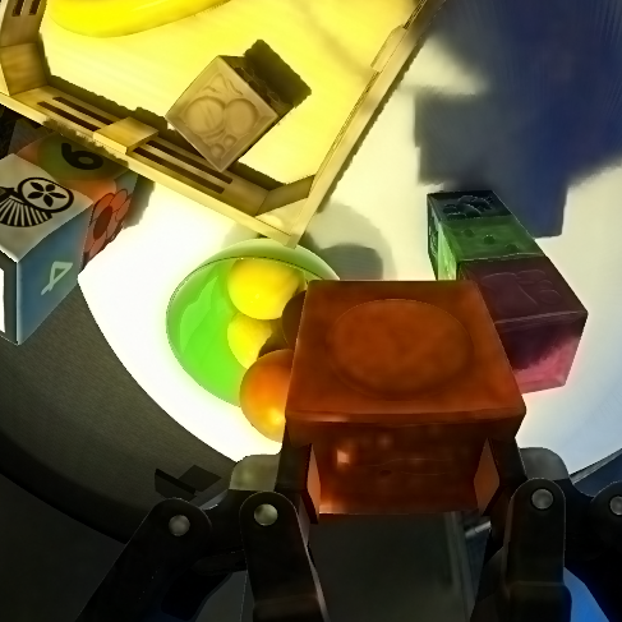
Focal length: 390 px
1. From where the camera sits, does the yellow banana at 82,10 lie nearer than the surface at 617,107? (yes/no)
Yes.
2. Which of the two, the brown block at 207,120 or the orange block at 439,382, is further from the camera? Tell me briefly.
The brown block is the more distant one.
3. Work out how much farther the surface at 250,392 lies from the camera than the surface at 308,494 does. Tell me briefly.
My estimate is 18.7cm.
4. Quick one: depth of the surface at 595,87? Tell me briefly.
Maybe 20.6cm.
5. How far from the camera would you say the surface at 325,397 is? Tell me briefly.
That's 8.8cm.
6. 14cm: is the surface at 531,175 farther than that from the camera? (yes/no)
Yes.
